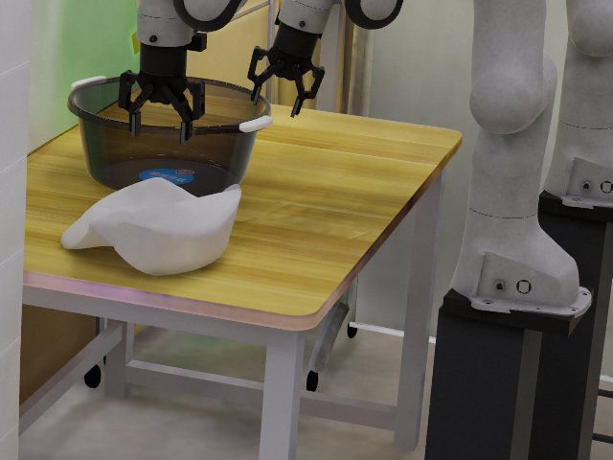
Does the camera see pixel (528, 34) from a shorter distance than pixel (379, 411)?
Yes
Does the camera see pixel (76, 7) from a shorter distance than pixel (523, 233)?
No
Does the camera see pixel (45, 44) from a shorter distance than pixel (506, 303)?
No
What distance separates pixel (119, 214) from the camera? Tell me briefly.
About 2.95 meters from the camera.
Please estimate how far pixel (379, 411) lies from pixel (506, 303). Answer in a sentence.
They're about 1.28 meters apart.
